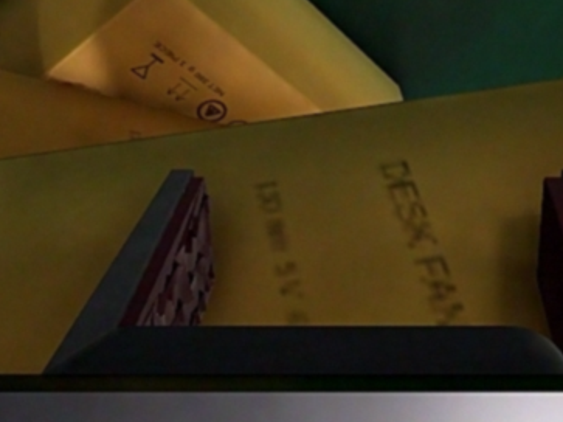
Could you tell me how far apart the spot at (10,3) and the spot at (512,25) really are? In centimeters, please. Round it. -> 24 centimeters.
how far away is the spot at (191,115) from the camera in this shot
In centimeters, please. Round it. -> 35 centimeters.
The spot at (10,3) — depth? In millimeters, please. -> 388 millimeters.
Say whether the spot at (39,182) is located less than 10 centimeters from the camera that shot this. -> No.
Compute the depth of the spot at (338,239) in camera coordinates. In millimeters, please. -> 156 millimeters.
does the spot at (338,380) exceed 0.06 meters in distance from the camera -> No.
